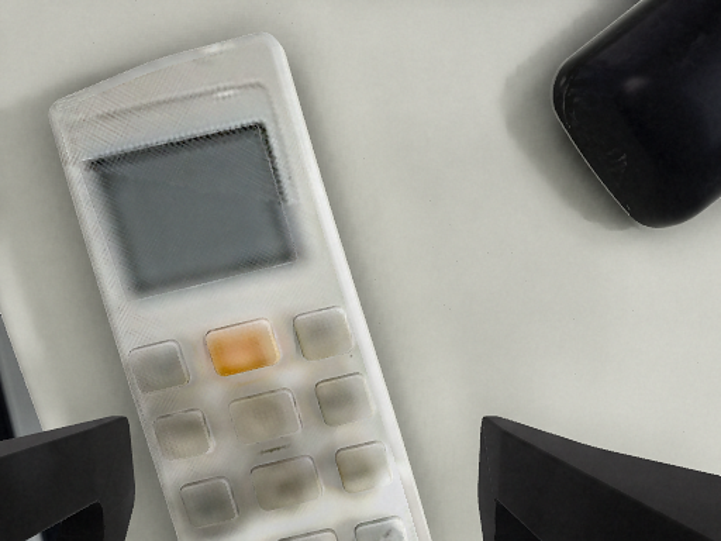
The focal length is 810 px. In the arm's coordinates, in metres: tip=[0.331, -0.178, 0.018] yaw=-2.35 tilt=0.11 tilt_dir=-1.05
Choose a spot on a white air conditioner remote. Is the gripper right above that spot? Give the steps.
White air conditioner remote: pixel (254, 312)
Where the gripper would land: (310, 405)
Offset right in the image ≈ -0.010 m
Offset up in the image ≈ 0.017 m
Image right, in the arm's axes = (cos(yaw), sin(yaw)) = (cos(-2.35), sin(-2.35)) = (-0.703, -0.711)
Image up, in the arm's axes = (-sin(yaw), cos(yaw)) = (0.711, -0.703)
Move = offset right · image right + offset up · image up = -0.010 · (-0.703, -0.711) + 0.017 · (0.711, -0.703) = (0.019, -0.005) m
Goal = tip + move = (0.331, -0.178) + (0.019, -0.005) = (0.350, -0.183) m
Length of the move = √(0.019² + (-0.005)²) = 0.01965 m
Lined up (within 0.02 m)? 0.01965 < 0.02, so yes
